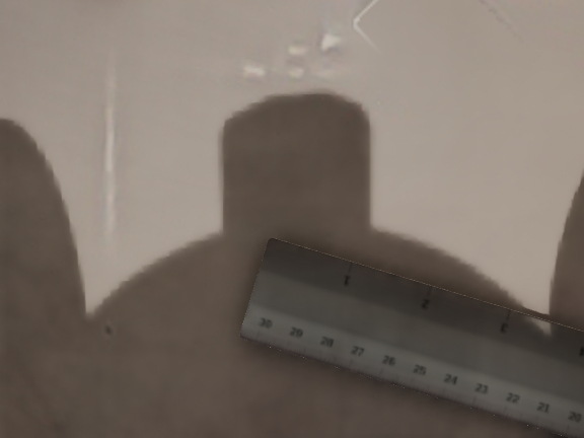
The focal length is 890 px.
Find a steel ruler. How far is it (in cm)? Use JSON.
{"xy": [498, 373], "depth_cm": 27.6}
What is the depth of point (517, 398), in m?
0.28
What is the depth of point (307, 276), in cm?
27.6
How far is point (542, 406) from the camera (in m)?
0.28
